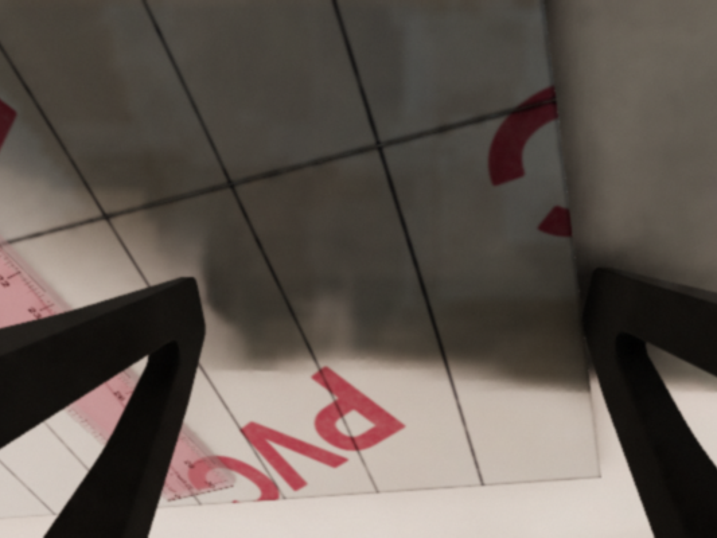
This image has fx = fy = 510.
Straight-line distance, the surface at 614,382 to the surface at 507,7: 6.8 cm.
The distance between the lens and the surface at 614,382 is 9.3 cm.
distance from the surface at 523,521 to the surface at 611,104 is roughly 12.4 cm
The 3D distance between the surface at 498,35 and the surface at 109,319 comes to 7.2 cm.
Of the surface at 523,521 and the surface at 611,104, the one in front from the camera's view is the surface at 611,104.
